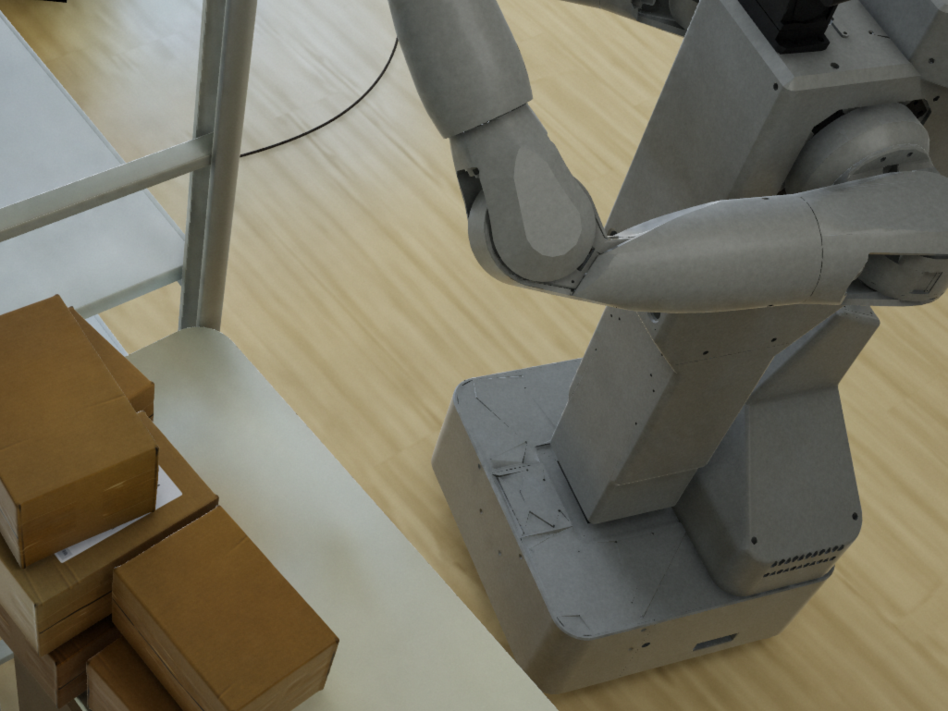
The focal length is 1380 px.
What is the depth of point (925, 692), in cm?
235.8
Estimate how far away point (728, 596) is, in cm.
211.3
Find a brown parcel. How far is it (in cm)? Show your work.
Location: (203, 605)
Endpoints: (157, 677), (283, 576)
Apparent span = sqrt((283 - 157)^2 + (677 - 576)^2) = 161 px
Physical span: about 14.9 cm
Depth = focal length * physical span / apparent span = 1380 * 14.9 / 161 = 127.7 cm
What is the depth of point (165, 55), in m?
3.043
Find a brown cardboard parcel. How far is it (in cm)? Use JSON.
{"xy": [41, 420], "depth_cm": 116.8}
